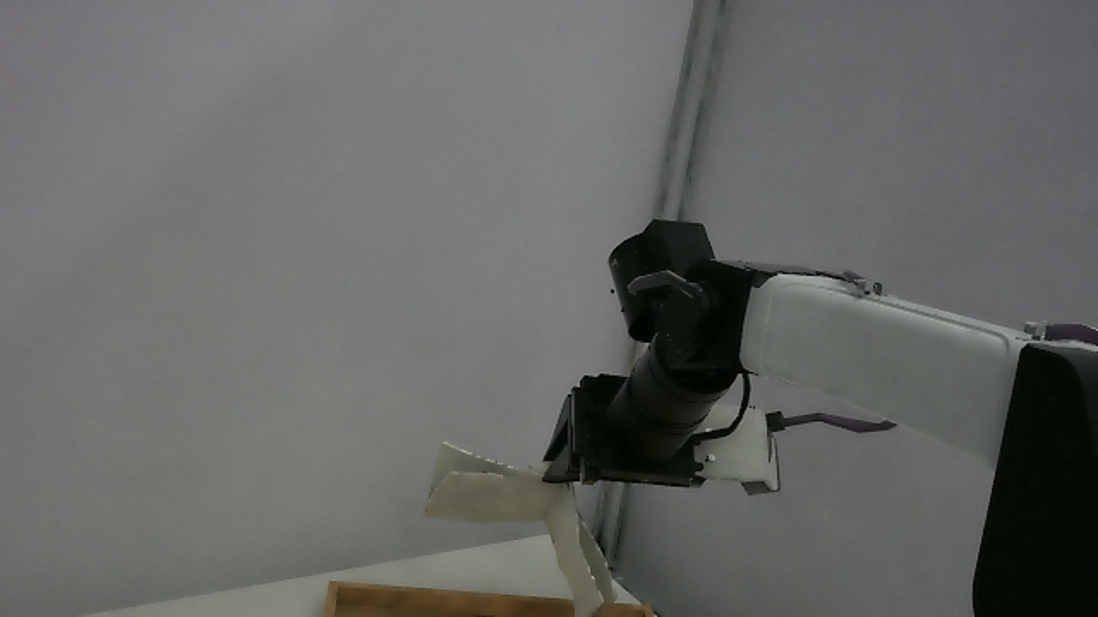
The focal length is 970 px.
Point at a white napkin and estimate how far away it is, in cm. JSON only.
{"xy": [489, 494], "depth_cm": 79.1}
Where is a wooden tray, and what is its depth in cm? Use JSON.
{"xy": [436, 599], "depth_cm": 82.4}
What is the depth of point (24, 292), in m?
0.67
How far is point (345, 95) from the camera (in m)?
0.75
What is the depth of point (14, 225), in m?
0.65
